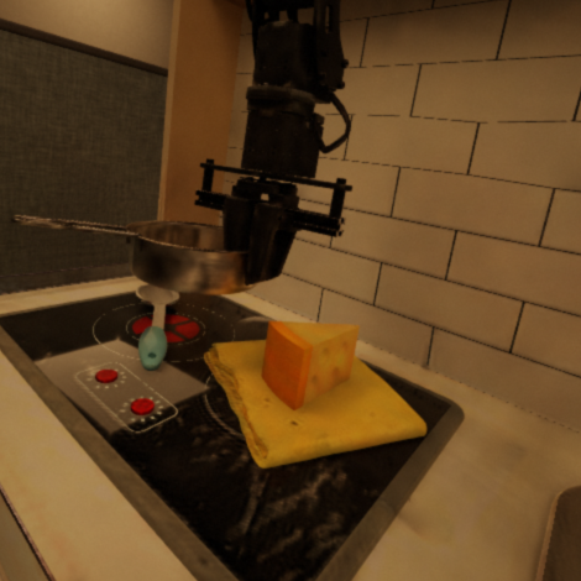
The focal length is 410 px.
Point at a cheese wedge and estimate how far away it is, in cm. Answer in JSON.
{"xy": [298, 370], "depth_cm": 20.9}
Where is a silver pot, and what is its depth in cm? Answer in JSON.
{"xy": [198, 252], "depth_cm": 22.8}
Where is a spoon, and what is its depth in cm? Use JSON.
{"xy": [152, 352], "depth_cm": 26.0}
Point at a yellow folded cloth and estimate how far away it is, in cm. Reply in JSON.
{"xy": [237, 371], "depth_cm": 24.2}
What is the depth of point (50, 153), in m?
0.42
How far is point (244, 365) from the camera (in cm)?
25.3
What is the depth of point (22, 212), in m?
0.42
